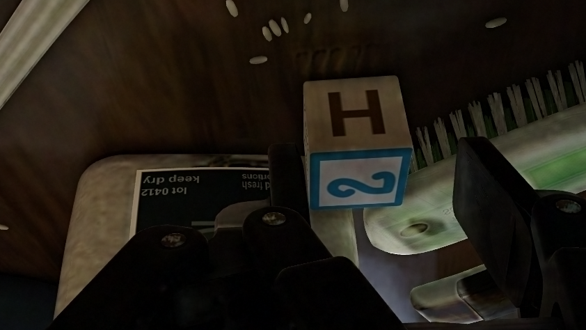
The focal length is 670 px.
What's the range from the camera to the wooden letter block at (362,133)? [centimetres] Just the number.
19.7
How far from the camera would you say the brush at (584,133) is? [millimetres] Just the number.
197
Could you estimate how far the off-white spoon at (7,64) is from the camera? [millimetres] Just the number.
194
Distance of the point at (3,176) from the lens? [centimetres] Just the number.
24.3
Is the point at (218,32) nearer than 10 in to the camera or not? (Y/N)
Y
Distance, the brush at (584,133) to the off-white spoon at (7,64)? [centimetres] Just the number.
17.1
